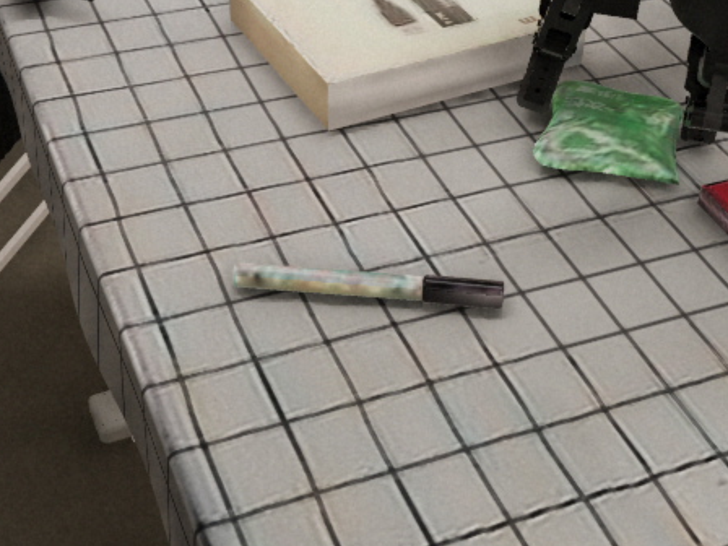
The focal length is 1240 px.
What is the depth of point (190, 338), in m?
0.657
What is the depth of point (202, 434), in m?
0.604
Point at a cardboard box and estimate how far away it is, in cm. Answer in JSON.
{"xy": [486, 65], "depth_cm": 85.0}
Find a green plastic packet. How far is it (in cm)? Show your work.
Position in the image: (623, 148)
Edge pixels: (549, 122), (675, 139)
Apparent size = √((675 − 549)² + (139 − 122)²) = 127 px
True size ≈ 8.2 cm
Depth = focal length × true size ÷ apparent size = 1240 × 8.2 ÷ 127 = 80.1 cm
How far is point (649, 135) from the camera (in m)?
0.801
